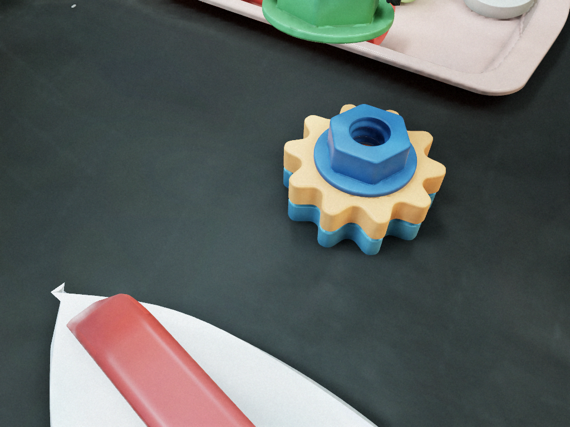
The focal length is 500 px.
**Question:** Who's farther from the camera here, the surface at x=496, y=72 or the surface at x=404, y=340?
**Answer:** surface at x=496, y=72

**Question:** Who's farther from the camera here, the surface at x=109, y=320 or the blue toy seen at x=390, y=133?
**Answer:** blue toy seen at x=390, y=133

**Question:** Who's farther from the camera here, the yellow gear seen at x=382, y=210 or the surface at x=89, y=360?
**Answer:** yellow gear seen at x=382, y=210

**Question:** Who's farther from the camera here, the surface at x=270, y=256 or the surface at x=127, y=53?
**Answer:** surface at x=127, y=53

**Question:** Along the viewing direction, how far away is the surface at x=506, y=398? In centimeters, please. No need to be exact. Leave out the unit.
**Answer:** 14

